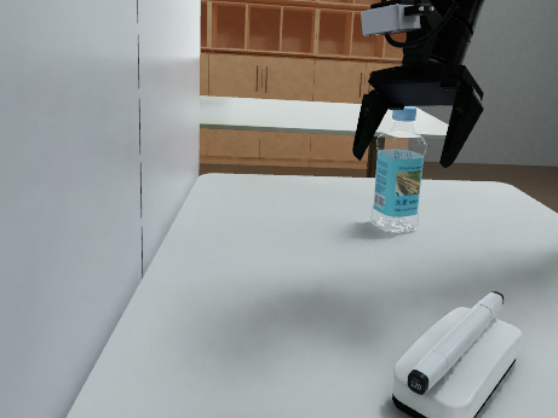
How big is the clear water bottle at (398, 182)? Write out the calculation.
Real size ≈ 15.2 cm
Edges: (394, 233), (403, 122)
Apparent size = √((403 − 394)² + (233 − 122)²) = 111 px
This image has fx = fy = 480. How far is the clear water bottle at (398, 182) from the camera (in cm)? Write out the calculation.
Depth = focal length × real size ÷ apparent size = 480 × 15.2 ÷ 111 = 65.7 cm
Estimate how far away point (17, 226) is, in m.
0.250
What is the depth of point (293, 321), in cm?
43.7
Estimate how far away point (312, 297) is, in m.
0.481
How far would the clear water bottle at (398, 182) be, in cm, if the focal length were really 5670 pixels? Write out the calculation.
Depth = focal length × real size ÷ apparent size = 5670 × 15.2 ÷ 111 = 776.4 cm
